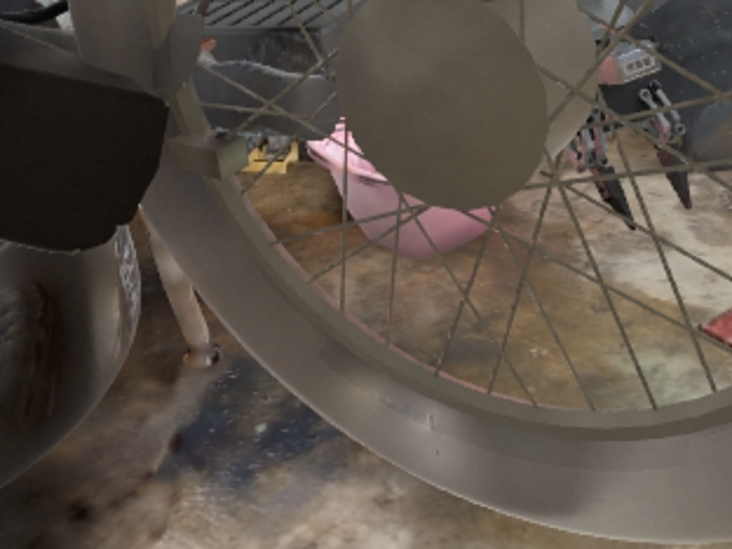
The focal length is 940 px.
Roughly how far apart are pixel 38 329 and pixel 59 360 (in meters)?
0.038

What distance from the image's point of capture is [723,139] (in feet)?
3.597

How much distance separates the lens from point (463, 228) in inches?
41.01

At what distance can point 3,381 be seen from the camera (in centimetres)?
74.6

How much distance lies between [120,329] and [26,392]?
5.19 inches

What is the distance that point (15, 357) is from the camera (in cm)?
75.1

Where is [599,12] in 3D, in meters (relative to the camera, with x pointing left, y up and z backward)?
(-0.208, 0.234, -0.843)

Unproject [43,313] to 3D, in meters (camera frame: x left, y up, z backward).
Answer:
(0.266, -0.032, -0.771)

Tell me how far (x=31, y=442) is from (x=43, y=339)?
8.9 cm

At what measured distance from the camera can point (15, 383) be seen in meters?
0.756

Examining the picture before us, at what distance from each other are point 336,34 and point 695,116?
1.518 feet

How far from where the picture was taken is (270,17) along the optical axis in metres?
1.312

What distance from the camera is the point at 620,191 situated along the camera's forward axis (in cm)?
84.9

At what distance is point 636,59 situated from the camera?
79.8cm

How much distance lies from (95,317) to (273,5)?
27.44 inches

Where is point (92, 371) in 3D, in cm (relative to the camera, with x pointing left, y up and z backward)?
(24.3, -8.6, -83.6)

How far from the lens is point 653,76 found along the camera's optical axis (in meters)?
1.123

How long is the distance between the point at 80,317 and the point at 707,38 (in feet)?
2.501
